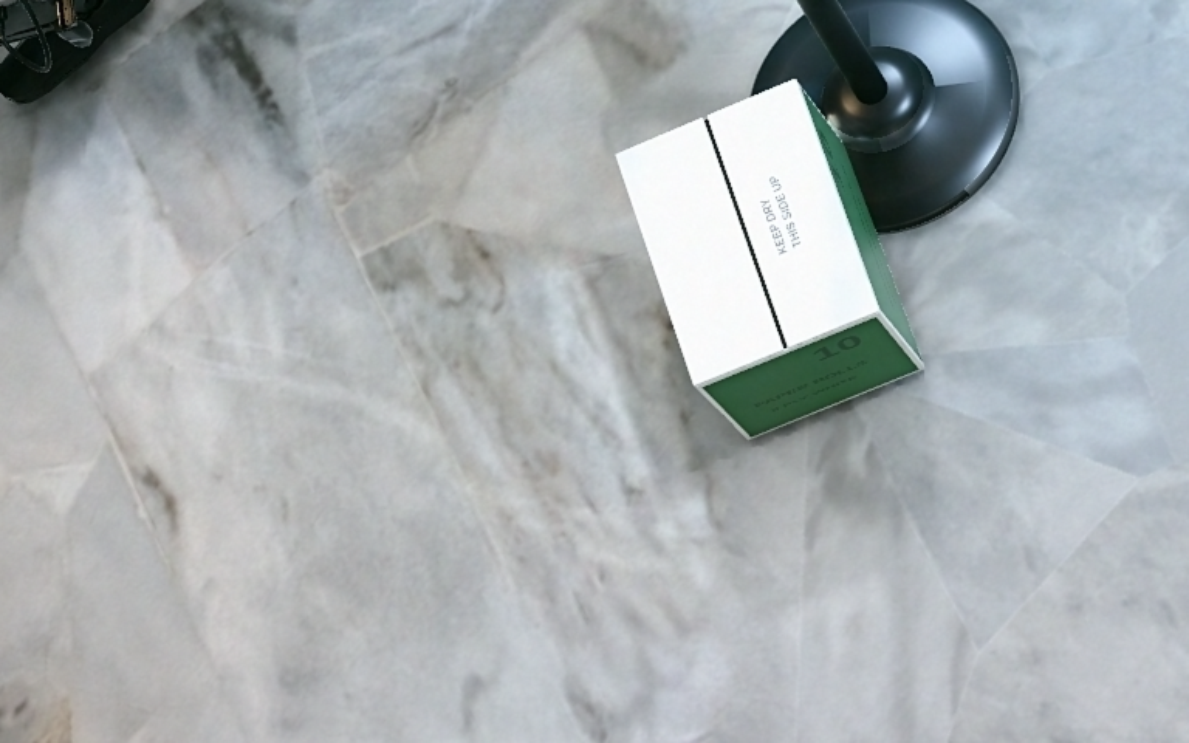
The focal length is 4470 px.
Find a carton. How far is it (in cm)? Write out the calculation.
Pixel: (754, 296)
Opposite edges: (712, 113), (822, 410)
Span in pixels = sqrt((822 - 712)**2 + (410 - 113)**2) = 317 px
Physical span ~ 31.7 cm
Depth = focal length * physical span / span in pixels = 4470 * 31.7 / 317 = 447.0 cm
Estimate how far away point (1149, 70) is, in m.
4.472
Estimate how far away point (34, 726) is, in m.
4.650
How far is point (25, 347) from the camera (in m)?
4.810
